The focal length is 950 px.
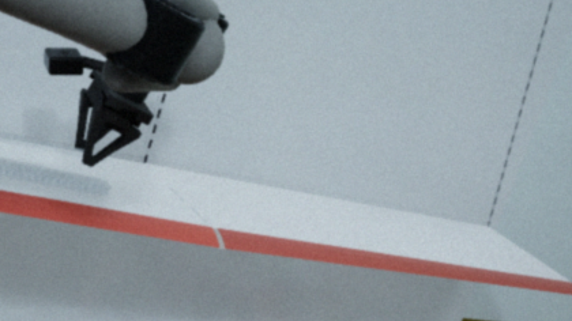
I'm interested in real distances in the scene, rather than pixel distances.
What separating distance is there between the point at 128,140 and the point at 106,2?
1.474 feet

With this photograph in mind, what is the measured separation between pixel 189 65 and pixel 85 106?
1.266 feet

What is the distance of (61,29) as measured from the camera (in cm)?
75.1

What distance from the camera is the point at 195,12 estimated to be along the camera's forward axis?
2.738ft

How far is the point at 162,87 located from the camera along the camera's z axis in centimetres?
88.1

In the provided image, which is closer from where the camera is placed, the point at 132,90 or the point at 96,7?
the point at 96,7

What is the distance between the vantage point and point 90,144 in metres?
1.181

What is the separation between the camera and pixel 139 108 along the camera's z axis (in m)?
1.172

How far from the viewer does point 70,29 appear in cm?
75.2

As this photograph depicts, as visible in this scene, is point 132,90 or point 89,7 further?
point 132,90

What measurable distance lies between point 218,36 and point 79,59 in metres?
0.319

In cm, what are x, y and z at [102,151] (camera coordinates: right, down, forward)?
(-23.1, -1.1, 119.3)

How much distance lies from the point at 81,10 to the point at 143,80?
11.4 centimetres

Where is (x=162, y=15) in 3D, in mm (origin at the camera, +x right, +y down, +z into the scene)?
(-102, -120, 786)

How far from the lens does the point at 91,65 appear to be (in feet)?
3.813

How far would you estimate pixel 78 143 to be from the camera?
1230 mm

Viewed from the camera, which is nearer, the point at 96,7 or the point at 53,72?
the point at 96,7
